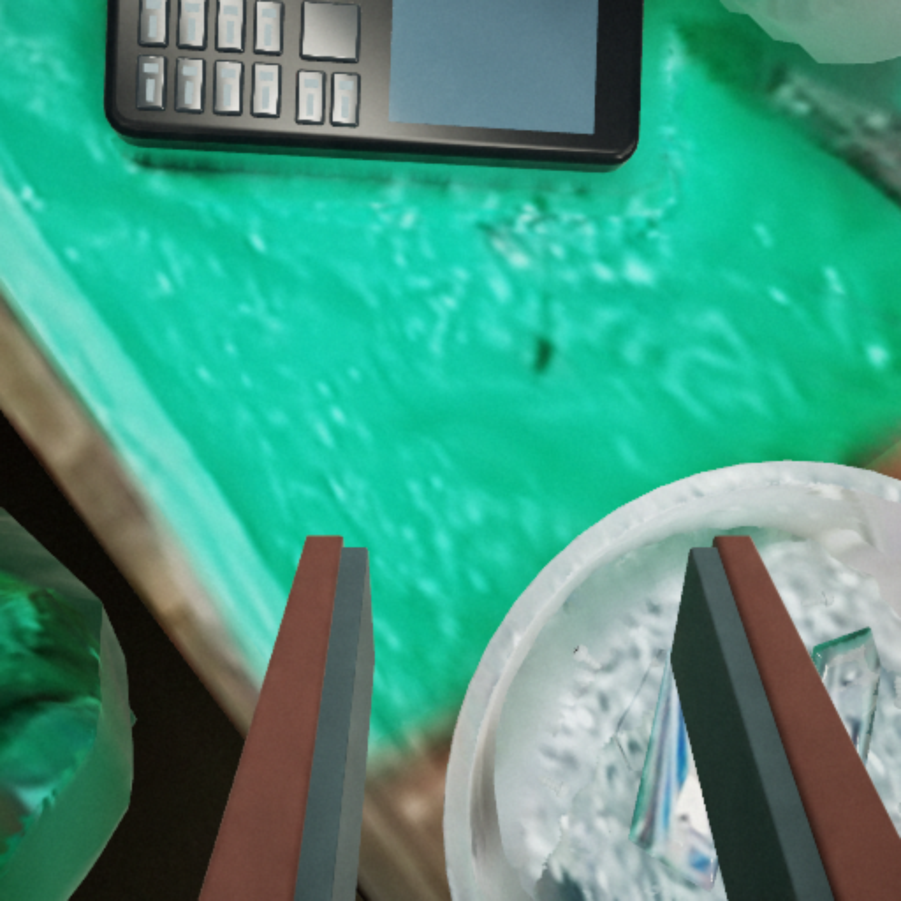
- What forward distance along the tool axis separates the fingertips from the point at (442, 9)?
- 6.4 inches
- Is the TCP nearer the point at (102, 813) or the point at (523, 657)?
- the point at (523, 657)
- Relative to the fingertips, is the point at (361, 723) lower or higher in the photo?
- lower
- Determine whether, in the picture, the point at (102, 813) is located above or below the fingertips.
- below
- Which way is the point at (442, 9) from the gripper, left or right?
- left
